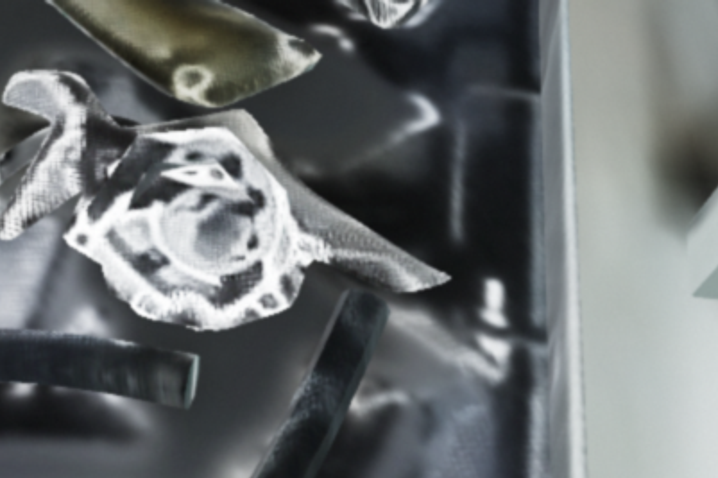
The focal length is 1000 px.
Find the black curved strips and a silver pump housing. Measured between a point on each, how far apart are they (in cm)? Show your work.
Black curved strips: pixel (110, 360), depth ≈ 40.1 cm
Silver pump housing: pixel (201, 208), depth ≈ 43.3 cm
Offset across the image ≈ 7.4 cm
Depth offset = 43.3 − 40.1 = 3.2 cm
Total distance = √(offset across the image² + depth offset²) = √(7.4² + 3.2²) = 8.1 cm
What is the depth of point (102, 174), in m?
0.440
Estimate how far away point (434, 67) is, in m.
0.491
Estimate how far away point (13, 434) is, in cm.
41.8
